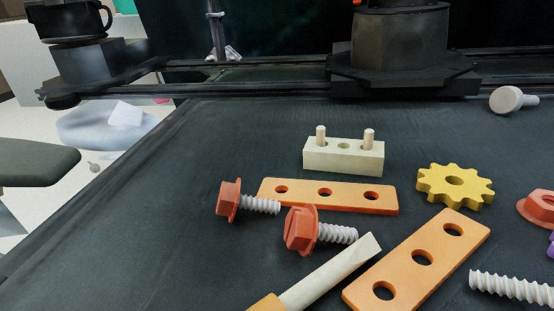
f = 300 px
[request] Is the yellow gear at 437,183 more remote from the camera than the red headed toy bolt at 297,222? True or false?
[reply] True.
[request] How far is the toy fastener at 498,104 from me, looking through this camera? Round it.
[reply] About 0.35 m.
[request] How far into the scene is the orange strip at 421,283, counting from the camera? Round it.
[reply] About 0.17 m.
[request] Find the depth of the short cream block at 314,154. Round it.
[reply] About 0.27 m.
[request] Which is closer: the surface at 35,142, the surface at 371,214?
[reply] The surface at 371,214.
[request] What margin of depth does the surface at 226,34 have over the surface at 469,111? Round it.
[reply] About 0.26 m.
